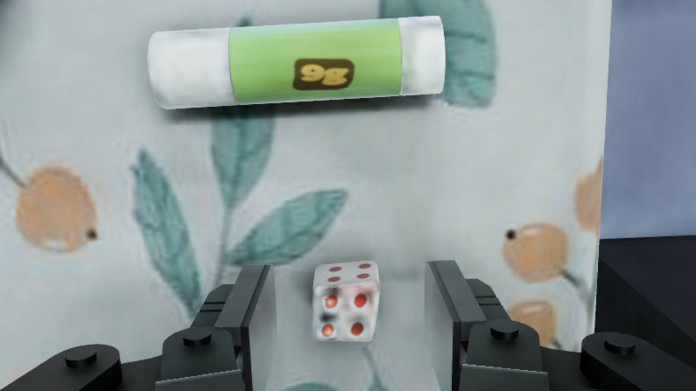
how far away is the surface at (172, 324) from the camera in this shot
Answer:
It's roughly 176 millimeters from the lens.
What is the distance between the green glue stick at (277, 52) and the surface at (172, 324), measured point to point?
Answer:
~83 millimeters
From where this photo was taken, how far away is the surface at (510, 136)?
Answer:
That's 163 millimeters.
